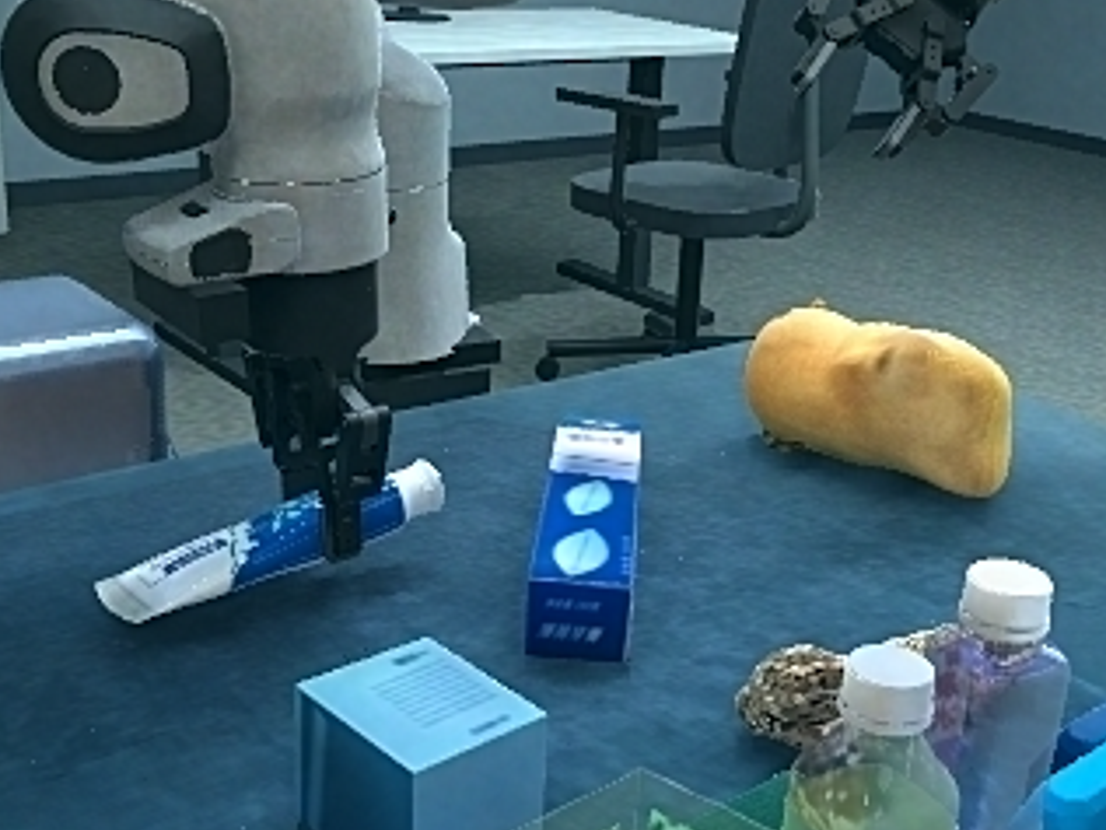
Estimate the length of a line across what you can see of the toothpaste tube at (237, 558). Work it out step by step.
Actual size ≈ 11.7 cm
Edges: (111, 612), (319, 525)
Apparent size = sqrt((319 - 111)^2 + (612 - 525)^2) = 225 px
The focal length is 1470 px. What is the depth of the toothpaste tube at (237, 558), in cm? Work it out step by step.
Distance = focal length * actual size / apparent size = 1470 * 11.7 / 225 = 76.4 cm
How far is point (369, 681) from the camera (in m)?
0.63
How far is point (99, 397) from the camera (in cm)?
117.4
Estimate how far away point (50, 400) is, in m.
1.15
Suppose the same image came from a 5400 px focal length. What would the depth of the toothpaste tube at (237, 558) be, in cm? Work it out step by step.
Distance = focal length * actual size / apparent size = 5400 * 11.7 / 225 = 280.8 cm
